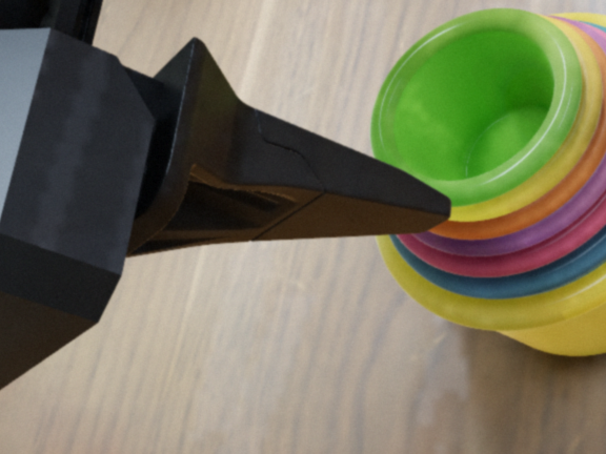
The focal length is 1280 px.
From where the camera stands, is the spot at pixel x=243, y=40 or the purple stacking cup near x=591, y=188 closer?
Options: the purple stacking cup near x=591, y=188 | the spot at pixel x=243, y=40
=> the purple stacking cup near x=591, y=188
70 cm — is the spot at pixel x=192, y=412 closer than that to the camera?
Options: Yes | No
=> Yes
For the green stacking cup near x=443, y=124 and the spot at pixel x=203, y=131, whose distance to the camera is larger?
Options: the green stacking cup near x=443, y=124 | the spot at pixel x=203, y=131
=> the green stacking cup near x=443, y=124
